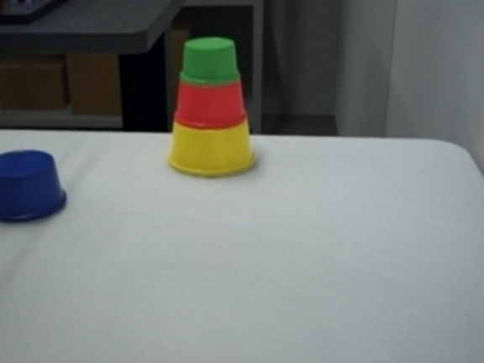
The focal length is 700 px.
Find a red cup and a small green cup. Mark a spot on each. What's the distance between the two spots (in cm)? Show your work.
Red cup: pixel (208, 110), depth ~ 65.3 cm
Small green cup: pixel (217, 67), depth ~ 64.4 cm
Difference across the image ~ 3.9 cm
Depth difference = 65.3 - 64.4 = 0.9 cm
Total distance = sqrt(difference across the image**2 + depth difference**2) = sqrt(3.9**2 + 0.9**2) = 4.0 cm
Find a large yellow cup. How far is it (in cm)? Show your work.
Location: (192, 149)
Edges: (170, 149), (251, 147)
Size in pixels = sqrt((251 - 170)**2 + (149 - 147)**2) = 81 px
Physical size ~ 7.8 cm
Distance = focal length * physical size / size in pixels = 700 * 7.8 / 81 = 67.4 cm
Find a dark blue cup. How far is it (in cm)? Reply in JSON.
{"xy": [18, 174], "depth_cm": 58.6}
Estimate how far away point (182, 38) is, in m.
2.378
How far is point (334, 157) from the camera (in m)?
0.696
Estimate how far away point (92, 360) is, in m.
0.422
